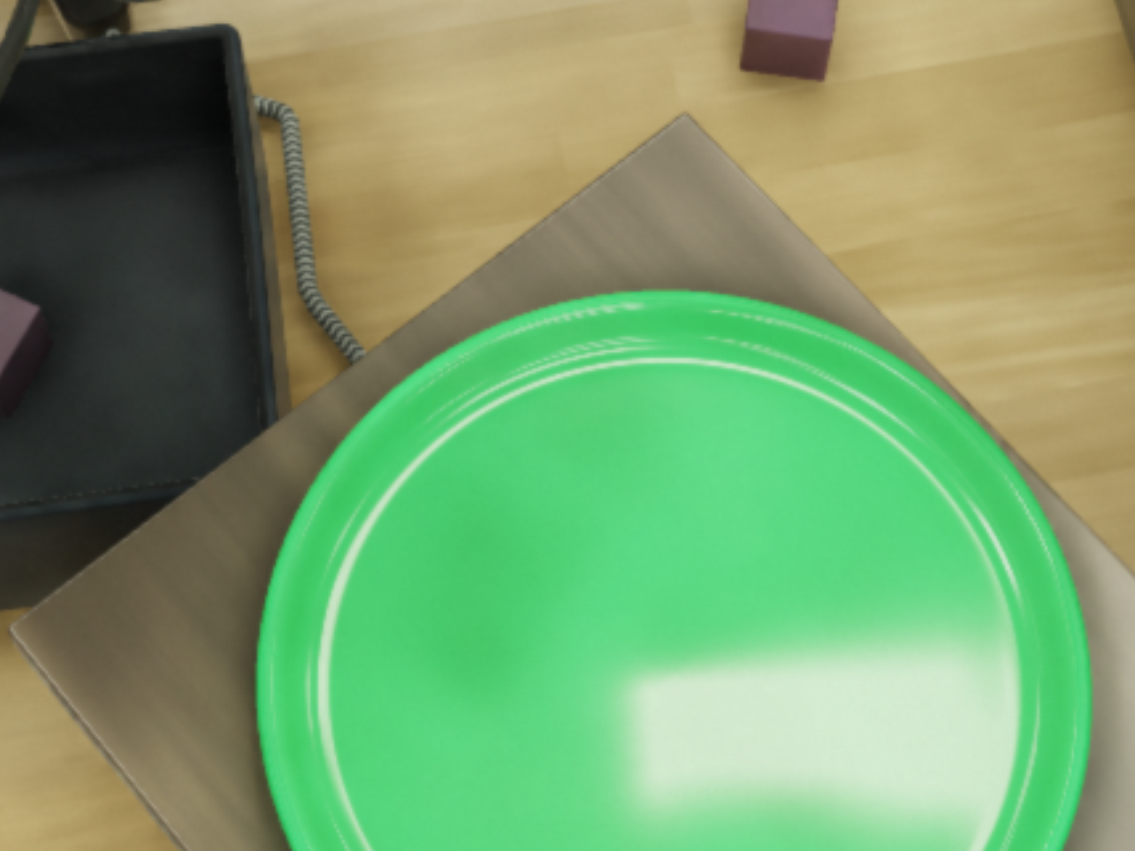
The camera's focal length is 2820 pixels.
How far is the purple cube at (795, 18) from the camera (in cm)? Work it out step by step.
Real span ≈ 2.5 cm
Edge pixels: (747, 12), (834, 23)
Span in pixels = √((834 - 747)² + (23 - 12)²) = 88 px
Distance from the camera = focal length · real span / span in pixels = 2820 · 2.5 / 88 = 80.1 cm
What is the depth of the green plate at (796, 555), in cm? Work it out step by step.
Real span ≈ 17.4 cm
Edge pixels: (262, 621), (1083, 621)
Span in pixels = 1083 - 262 = 821 px
Distance from the camera = focal length · real span / span in pixels = 2820 · 17.4 / 821 = 59.8 cm
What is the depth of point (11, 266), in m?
0.787
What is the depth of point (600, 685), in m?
0.594
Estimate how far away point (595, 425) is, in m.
0.620
